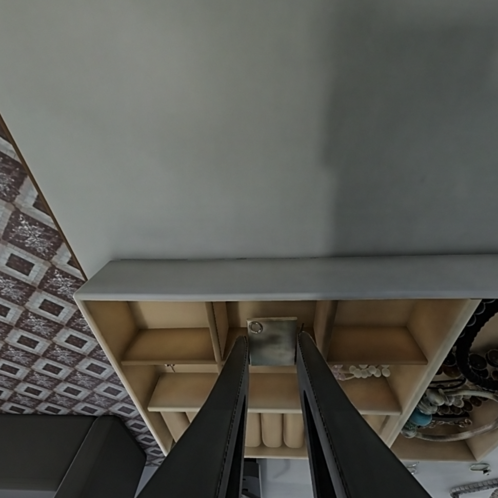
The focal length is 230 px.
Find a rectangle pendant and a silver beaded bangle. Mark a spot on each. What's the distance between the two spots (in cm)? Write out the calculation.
Rectangle pendant: pixel (278, 351), depth ≈ 9.7 cm
Silver beaded bangle: pixel (421, 408), depth ≈ 13.1 cm
Offset across the image ≈ 9.5 cm
Depth offset = 13.1 - 9.7 = 3.4 cm
Total distance = √(offset across the image² + depth offset²) = √(9.5² + 3.4²) = 10.1 cm
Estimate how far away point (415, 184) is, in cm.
8.6
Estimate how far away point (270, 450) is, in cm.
16.6
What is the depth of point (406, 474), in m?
0.043
